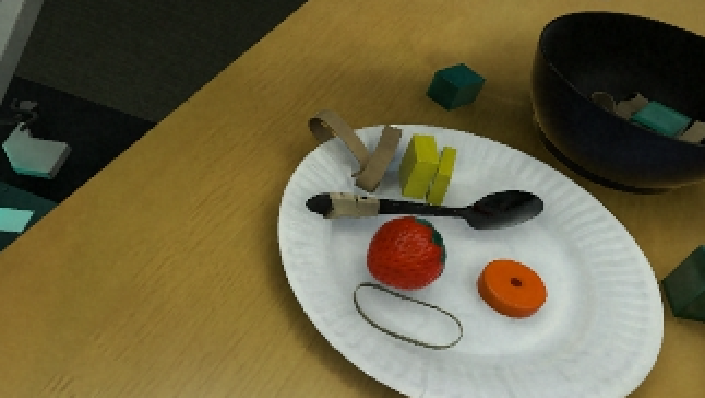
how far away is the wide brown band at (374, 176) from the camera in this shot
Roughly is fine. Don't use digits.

Thirty-eight centimetres

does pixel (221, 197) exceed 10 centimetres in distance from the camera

Yes

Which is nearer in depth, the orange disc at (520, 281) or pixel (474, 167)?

The orange disc at (520, 281)

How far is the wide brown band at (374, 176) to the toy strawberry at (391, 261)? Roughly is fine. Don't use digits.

Nine centimetres

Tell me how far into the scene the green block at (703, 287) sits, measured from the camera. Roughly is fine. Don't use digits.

Thirty-six centimetres

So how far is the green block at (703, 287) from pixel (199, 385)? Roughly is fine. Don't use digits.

Twenty-nine centimetres

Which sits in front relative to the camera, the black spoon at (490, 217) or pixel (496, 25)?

The black spoon at (490, 217)

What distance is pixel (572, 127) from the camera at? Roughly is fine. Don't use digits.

Forty-two centimetres

